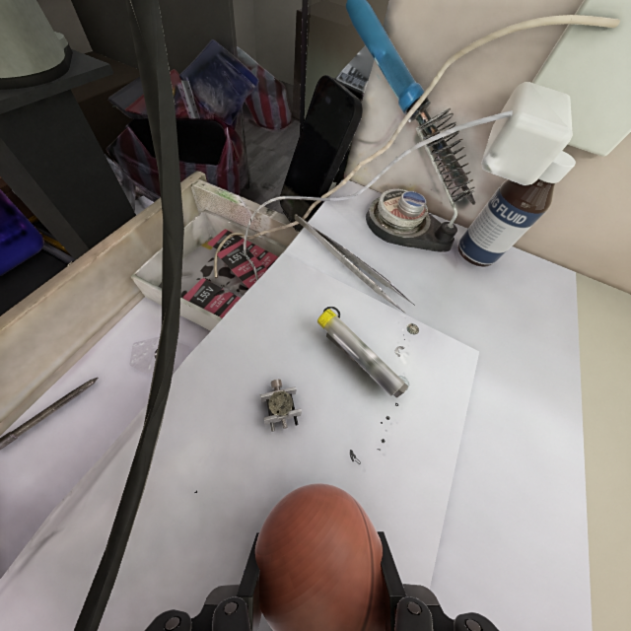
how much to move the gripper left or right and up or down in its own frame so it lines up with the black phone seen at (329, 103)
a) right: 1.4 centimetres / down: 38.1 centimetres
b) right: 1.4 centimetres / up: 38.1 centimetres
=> b)
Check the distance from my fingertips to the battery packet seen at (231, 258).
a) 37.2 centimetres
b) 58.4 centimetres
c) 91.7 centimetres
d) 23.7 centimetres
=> a)
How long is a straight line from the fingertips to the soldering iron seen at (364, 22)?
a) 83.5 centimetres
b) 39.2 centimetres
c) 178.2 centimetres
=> b)
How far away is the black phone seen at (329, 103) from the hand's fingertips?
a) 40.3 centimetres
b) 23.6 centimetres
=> a)
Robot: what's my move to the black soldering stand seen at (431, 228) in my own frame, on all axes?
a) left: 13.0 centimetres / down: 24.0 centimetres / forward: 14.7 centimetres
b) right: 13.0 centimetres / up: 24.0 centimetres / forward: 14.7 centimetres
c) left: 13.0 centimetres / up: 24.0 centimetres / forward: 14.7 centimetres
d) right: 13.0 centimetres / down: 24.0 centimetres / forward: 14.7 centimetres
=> b)
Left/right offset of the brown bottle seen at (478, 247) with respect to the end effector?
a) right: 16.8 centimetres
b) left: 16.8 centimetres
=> a)
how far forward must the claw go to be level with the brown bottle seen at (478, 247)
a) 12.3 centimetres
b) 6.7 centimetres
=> a)
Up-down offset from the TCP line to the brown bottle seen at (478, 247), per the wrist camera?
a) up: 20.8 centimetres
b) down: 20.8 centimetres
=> a)
